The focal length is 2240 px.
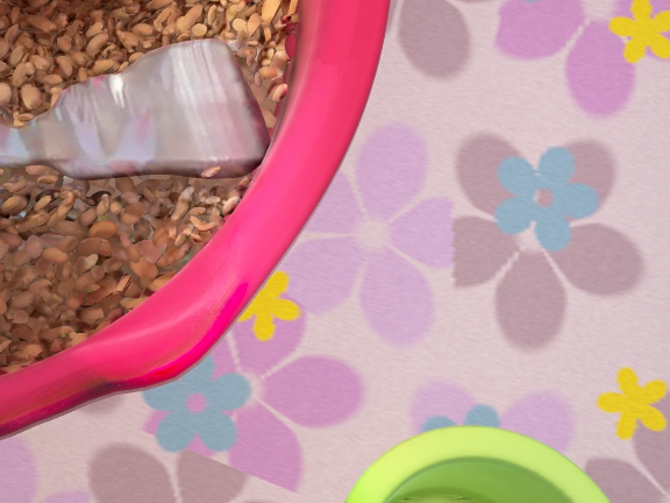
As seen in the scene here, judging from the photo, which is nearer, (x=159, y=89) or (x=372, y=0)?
(x=372, y=0)

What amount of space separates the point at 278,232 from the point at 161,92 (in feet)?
0.431

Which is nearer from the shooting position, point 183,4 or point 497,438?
point 497,438

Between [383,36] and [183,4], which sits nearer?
[383,36]

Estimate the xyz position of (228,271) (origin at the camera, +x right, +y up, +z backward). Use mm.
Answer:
(-41, -8, -866)

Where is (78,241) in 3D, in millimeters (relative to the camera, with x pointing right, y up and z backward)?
(-110, 4, -964)

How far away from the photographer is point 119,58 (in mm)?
987

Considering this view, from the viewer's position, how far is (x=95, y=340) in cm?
86.4

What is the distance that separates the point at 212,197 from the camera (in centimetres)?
96.6

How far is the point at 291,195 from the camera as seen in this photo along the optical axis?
0.873 m

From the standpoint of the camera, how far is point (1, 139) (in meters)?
0.960

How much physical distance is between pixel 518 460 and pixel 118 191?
223 millimetres

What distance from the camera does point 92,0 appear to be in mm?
1005

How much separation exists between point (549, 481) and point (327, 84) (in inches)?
7.08

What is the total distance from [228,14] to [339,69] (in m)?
0.125

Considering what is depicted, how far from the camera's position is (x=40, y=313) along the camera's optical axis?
37.41 inches

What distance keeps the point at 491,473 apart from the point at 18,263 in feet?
0.714

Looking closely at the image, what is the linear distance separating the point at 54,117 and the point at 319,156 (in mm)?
148

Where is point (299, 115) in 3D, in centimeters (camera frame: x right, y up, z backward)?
(-1.4, 5.3, -88.3)

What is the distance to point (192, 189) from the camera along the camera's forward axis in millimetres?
967

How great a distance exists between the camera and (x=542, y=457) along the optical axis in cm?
88.9
